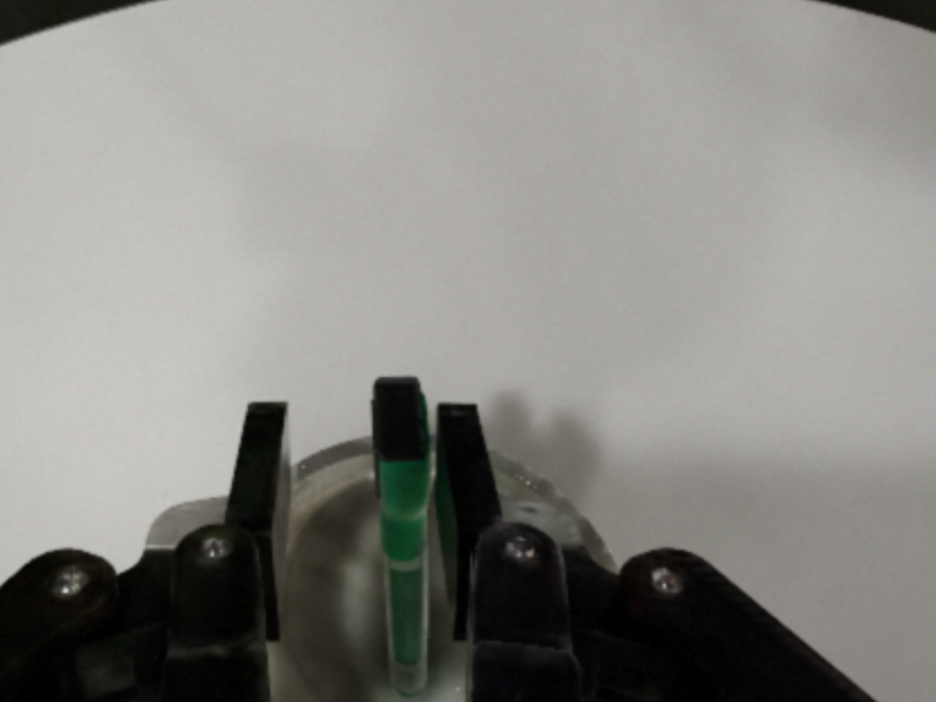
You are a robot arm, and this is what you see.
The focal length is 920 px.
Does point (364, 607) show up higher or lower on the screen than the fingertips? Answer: lower
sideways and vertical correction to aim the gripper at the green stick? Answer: 1.0 cm right / 5.3 cm down
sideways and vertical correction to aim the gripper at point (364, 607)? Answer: 0.2 cm right / 9.7 cm down
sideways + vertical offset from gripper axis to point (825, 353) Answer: 14.5 cm right / 3.7 cm down
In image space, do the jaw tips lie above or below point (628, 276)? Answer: below
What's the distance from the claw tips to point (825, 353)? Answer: 18.3 cm
